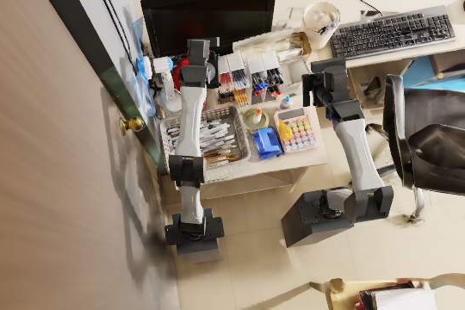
From the lens, the white jointed appliance at (173,98) is about 1.54 m away.
The gray basket at (243,157) lies at roughly 1.52 m from the camera.
The breadth of the pink calculator is about 0.11 m.
Of the pink calculator and the black office chair at (411,121), the one in front from the camera's view is the pink calculator.
